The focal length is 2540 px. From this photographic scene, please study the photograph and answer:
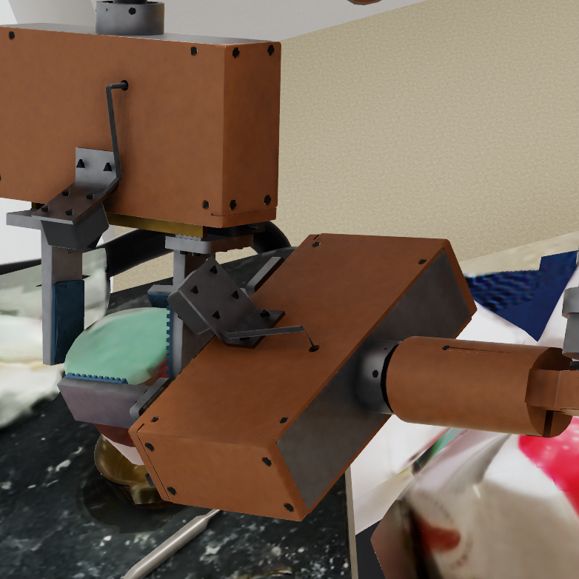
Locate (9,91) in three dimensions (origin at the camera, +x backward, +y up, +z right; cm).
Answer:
(-128.6, 10.0, -14.1)

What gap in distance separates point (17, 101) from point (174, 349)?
151 mm

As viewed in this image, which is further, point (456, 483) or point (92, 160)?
point (456, 483)

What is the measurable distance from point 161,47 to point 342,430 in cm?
20.8

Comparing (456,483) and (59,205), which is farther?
(456,483)

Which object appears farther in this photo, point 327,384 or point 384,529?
point 384,529

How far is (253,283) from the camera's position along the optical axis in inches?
49.50

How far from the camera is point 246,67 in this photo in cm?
121.0

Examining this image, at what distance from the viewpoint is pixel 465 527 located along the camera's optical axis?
1.789 m

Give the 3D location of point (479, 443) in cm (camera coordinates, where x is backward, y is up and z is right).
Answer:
(-186.7, -11.3, 13.9)

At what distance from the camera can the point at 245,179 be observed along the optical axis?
1.220 meters

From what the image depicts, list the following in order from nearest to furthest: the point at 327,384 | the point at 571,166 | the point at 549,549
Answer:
the point at 327,384, the point at 549,549, the point at 571,166

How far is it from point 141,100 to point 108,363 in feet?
0.447

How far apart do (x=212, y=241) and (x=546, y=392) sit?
0.206 meters

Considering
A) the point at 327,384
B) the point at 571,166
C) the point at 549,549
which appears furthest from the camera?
the point at 571,166

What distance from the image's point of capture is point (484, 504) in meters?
1.745

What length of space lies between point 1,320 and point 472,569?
0.394 meters

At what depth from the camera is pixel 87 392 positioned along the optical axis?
1250 millimetres

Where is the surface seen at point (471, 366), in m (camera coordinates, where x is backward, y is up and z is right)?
(-1.122, -0.034, 0.080)

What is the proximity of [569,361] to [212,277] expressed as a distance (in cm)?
18.8

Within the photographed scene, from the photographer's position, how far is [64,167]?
1.269m

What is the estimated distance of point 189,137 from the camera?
3.990 feet

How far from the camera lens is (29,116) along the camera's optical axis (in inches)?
50.35
